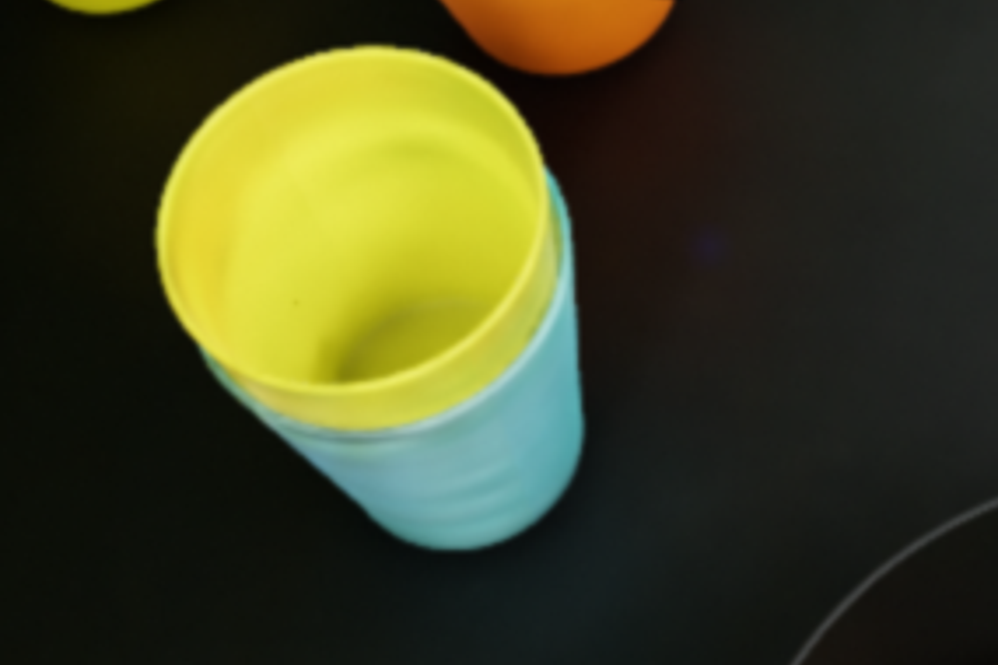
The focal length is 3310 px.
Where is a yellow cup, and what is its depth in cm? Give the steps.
Pixel: (288, 239)
Edge pixels: (158, 261), (549, 218)
Size in pixels = √((549 − 158)² + (261 − 218)²) = 393 px
Real size ≈ 7.8 cm
Distance = focal length × real size / size in pixels = 3310 × 7.8 / 393 = 65.7 cm
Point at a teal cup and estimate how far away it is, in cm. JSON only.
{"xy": [527, 463], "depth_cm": 68.4}
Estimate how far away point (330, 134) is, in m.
0.687
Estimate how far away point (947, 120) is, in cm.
74.9
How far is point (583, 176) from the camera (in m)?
0.762
